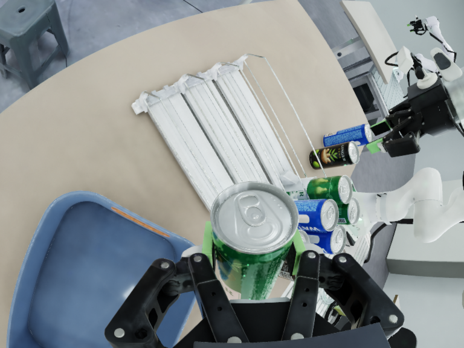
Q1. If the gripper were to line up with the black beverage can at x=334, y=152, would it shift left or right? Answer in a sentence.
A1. In this image, the black beverage can at x=334, y=152 sits on the gripper's right.

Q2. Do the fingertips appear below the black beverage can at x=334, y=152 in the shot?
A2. Yep.

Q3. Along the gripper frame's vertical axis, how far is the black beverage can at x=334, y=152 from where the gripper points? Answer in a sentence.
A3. For the arm to point straight at the black beverage can at x=334, y=152, its up/down shift in the gripper's frame is 0.034 m down.

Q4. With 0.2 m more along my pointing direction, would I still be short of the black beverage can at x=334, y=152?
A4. yep

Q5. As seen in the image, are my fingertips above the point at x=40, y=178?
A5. Nope.

